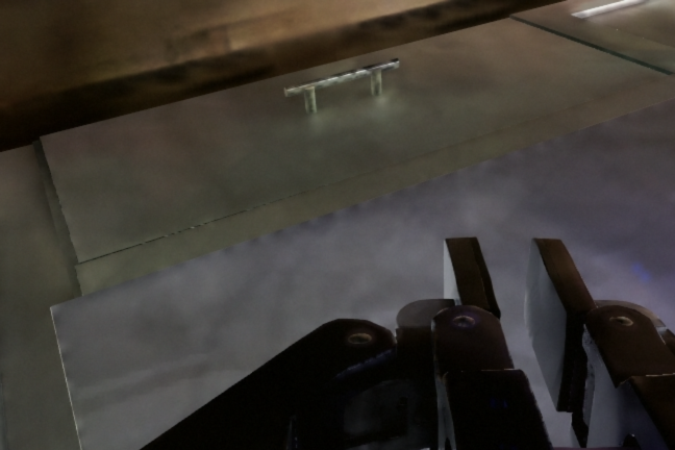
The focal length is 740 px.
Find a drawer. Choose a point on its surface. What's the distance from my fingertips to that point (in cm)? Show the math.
Where the fingertips would meet: at (498, 278), depth ~ 17.3 cm
Drawer: at (325, 115), depth ~ 75.9 cm
Forward = object depth - fingertip depth = 75.9 - 17.3 = 58.6 cm
Right of the fingertips ~ -9.9 cm
Down from the fingertips ~ -14.5 cm
Total distance = sqrt(forward**2 + right**2 + down**2) = sqrt(58.6**2 + (-9.9)**2 + (-14.5)**2) = 61.2 cm
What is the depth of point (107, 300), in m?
0.25
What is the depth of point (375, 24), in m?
1.07
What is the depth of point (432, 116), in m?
0.73
